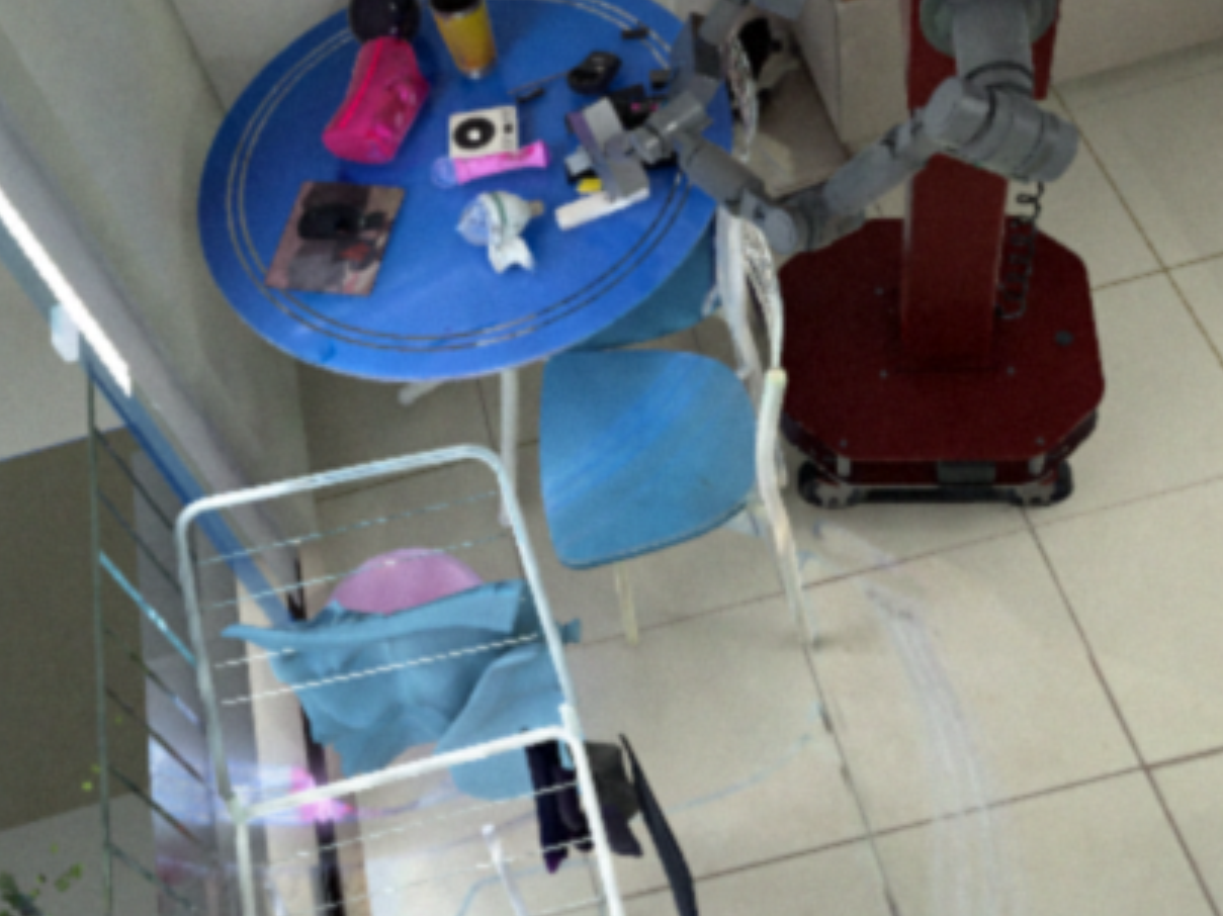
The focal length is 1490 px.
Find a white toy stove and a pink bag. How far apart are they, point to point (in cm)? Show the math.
White toy stove: pixel (468, 125), depth ≈ 244.0 cm
Pink bag: pixel (377, 138), depth ≈ 242.2 cm
Offset in the image plane ≈ 15.0 cm
Depth offset = 244.0 - 242.2 = 1.8 cm
Total distance = sqrt(offset in the image plane^2 + depth offset^2) = sqrt(15.0^2 + 1.8^2) = 15.1 cm
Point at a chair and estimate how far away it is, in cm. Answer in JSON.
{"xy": [614, 447], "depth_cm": 241.1}
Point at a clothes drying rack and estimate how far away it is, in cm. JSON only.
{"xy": [186, 514], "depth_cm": 199.4}
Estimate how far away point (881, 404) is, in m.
2.533
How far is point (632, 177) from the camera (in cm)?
218.5
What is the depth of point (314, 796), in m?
1.882
